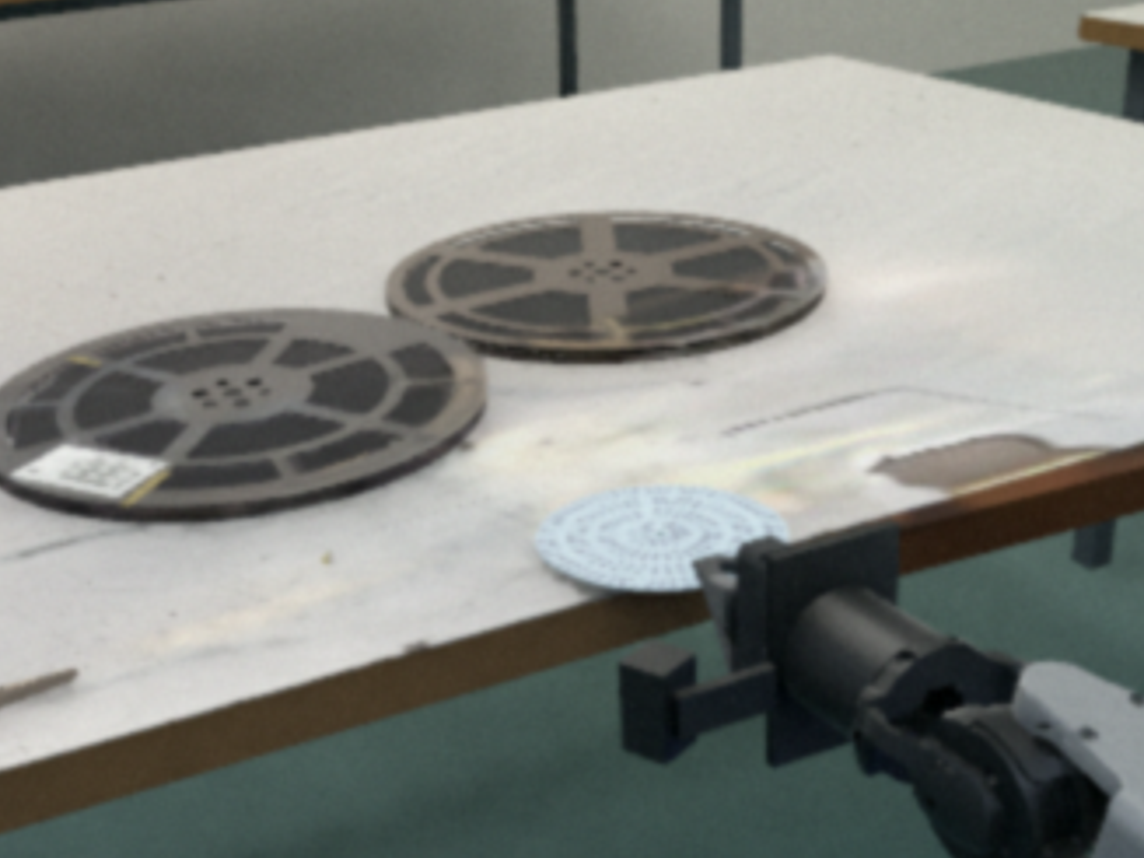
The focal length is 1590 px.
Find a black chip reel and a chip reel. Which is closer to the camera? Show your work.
Black chip reel: pixel (211, 439), depth ≈ 95.8 cm
Chip reel: pixel (673, 267), depth ≈ 120.2 cm
Compare the depths: 95.8 < 120.2
Closer to the camera: black chip reel
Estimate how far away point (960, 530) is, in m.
0.83
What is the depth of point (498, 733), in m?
2.07
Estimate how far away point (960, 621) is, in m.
2.25
